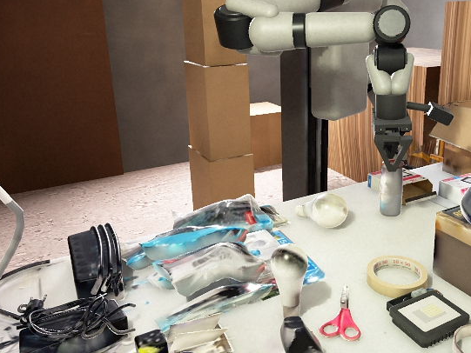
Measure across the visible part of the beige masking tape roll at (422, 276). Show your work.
True size ≈ 9.7 cm
Opposite edges: (366, 276), (427, 276)
Apparent size = 427 - 366 = 61 px
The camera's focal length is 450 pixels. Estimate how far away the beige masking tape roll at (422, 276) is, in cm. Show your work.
Depth = focal length × true size / apparent size = 450 × 9.7 / 61 = 71.6 cm
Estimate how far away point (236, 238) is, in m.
0.779
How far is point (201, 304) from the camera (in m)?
0.659
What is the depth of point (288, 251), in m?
0.617
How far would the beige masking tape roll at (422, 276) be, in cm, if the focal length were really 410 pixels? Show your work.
Depth = focal length × true size / apparent size = 410 × 9.7 / 61 = 65.2 cm
